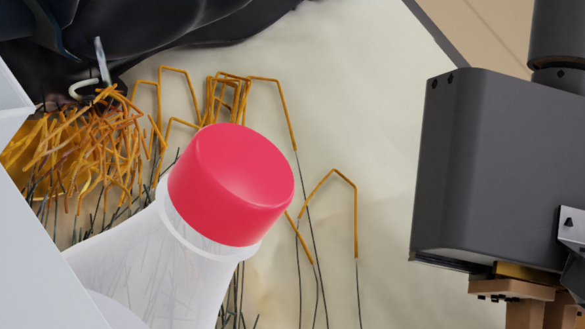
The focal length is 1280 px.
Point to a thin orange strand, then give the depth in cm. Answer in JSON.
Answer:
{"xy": [294, 228], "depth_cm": 68.4}

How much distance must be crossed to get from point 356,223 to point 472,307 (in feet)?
0.269

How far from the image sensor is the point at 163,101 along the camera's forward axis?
704mm

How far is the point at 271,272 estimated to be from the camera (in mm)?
656

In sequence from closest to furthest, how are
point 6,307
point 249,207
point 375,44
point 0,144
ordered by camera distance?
point 6,307 < point 249,207 < point 0,144 < point 375,44

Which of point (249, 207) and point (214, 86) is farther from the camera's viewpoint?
point (214, 86)

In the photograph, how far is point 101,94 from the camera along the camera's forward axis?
2.093 feet

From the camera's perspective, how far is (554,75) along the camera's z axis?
641 millimetres

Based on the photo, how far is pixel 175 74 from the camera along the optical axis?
0.726 m

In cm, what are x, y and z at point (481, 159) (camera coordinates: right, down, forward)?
(8.9, -0.2, 60.2)

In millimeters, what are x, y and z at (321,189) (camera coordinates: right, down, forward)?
(16, 14, 724)

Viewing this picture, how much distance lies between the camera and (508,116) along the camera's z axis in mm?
611

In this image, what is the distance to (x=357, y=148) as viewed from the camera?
769 millimetres

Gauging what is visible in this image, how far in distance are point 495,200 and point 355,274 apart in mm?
113

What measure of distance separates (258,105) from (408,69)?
15.4 cm

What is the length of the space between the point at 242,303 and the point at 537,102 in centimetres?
17.4

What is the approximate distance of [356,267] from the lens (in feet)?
2.260

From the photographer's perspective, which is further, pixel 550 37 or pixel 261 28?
pixel 261 28
